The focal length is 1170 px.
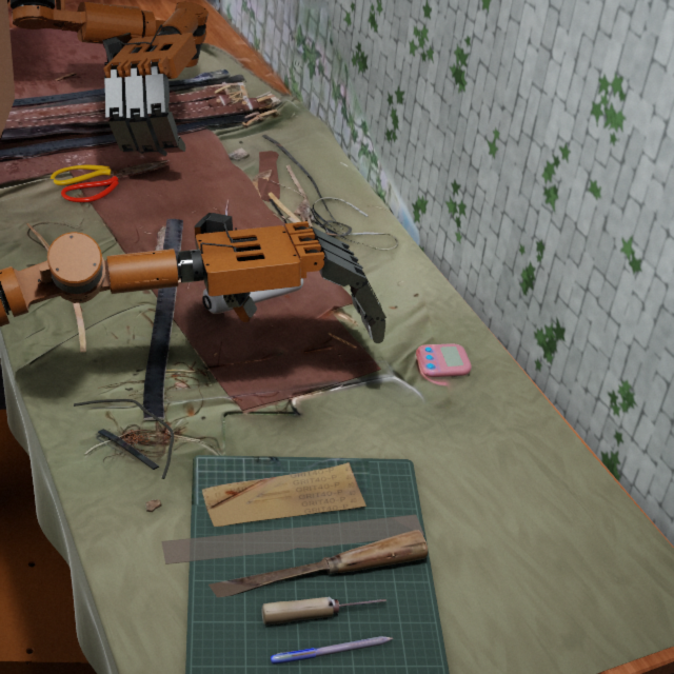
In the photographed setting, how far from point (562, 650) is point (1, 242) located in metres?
1.11

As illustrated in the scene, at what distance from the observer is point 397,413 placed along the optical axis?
5.517 ft

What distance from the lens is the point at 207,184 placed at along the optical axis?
2.11 meters

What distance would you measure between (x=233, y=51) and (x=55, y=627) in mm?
1321

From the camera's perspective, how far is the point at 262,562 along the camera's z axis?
1.44 metres

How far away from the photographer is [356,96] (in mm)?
2189

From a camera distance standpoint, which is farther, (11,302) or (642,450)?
(642,450)

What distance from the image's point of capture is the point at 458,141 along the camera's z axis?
1878 mm

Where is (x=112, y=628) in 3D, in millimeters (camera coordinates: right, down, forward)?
(-260, 336, 1348)

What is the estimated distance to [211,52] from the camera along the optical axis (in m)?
2.54

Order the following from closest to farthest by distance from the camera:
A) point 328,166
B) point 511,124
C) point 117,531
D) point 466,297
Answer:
1. point 117,531
2. point 511,124
3. point 466,297
4. point 328,166

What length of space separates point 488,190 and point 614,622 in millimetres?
710

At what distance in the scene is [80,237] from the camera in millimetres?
1435

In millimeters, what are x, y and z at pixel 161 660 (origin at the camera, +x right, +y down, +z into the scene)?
(-198, 366, 1319)

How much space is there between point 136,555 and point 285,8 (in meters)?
1.37

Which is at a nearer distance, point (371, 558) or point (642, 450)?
point (371, 558)

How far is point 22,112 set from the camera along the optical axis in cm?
225.2
